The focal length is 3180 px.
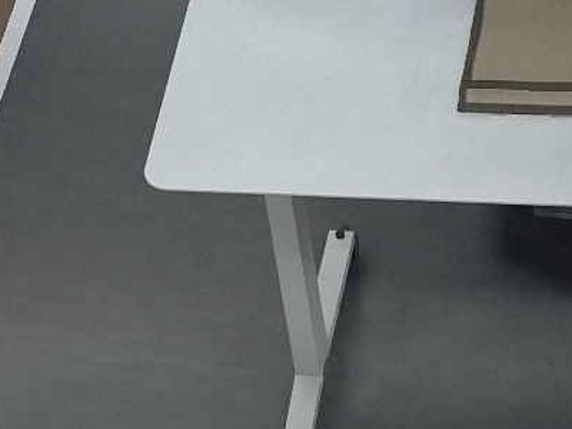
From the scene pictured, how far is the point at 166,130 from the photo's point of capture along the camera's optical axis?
14.441ft

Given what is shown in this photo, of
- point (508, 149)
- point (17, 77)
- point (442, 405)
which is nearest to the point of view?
point (508, 149)

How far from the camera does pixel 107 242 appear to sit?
535.7 cm

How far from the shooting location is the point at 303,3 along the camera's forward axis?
454.9cm

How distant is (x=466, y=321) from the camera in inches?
202.74

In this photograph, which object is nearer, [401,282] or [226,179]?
[226,179]

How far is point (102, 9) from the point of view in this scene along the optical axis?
574.9cm

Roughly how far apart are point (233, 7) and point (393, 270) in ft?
2.71

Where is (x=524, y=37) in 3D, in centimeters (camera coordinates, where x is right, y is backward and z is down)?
(33.2, -444.1, -24.6)

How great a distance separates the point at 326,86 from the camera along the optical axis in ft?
14.52

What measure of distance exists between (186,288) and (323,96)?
0.93 meters

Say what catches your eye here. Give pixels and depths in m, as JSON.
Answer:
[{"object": "brown towel", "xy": [535, 20], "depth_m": 4.462}]

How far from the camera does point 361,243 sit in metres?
5.29

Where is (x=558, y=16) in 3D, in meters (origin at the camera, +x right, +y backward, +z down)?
(0.382, -4.463, -0.278)

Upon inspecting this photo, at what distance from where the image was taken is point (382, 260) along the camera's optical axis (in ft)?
17.25

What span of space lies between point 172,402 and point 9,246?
0.47 metres

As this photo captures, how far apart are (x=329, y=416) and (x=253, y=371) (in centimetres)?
16.2

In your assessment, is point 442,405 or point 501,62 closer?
point 501,62
